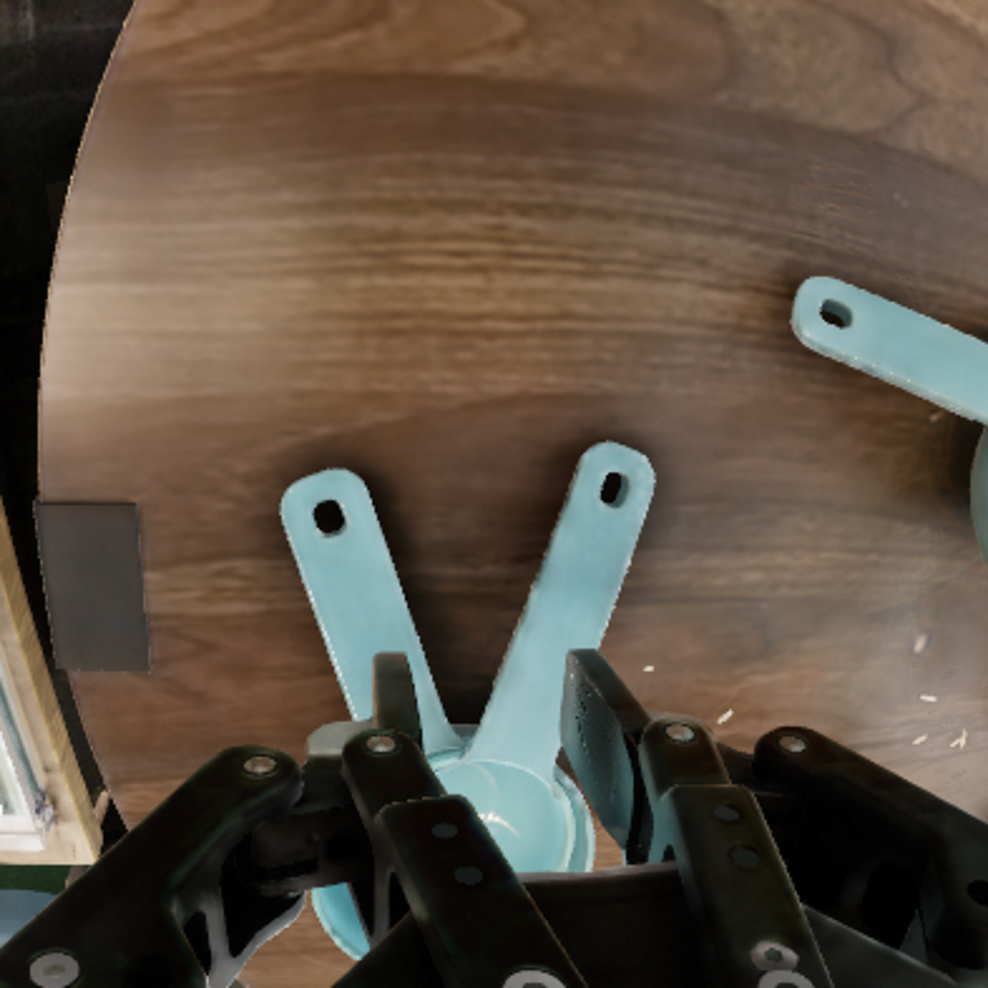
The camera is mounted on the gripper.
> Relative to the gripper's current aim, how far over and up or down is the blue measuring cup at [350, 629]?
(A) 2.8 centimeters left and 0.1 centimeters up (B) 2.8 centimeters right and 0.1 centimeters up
(A)
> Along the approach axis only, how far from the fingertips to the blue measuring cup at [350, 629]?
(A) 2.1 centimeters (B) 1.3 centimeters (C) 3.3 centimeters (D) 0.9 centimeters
(C)
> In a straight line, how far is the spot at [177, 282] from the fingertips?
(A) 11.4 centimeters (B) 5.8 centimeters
(A)
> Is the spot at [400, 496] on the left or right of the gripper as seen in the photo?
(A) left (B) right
(A)
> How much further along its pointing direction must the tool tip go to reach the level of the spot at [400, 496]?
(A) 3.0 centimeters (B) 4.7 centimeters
(B)
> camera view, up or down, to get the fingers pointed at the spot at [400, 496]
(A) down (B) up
(B)
